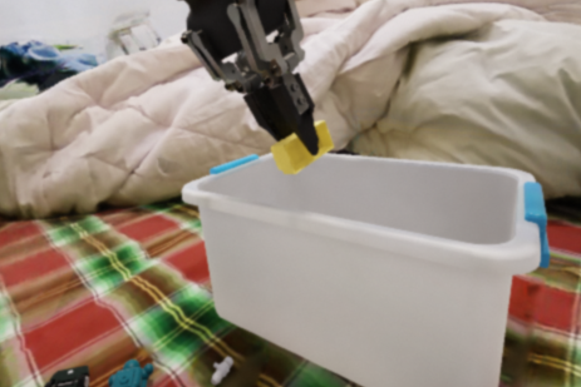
Planning a pinch grasp on the white plastic bin: how wide is it? Measure in cm. Format: JSON
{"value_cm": 23.0}
For this image, determine the depth of the white plastic bin. Measure in cm. Format: JSON
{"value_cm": 22.4}
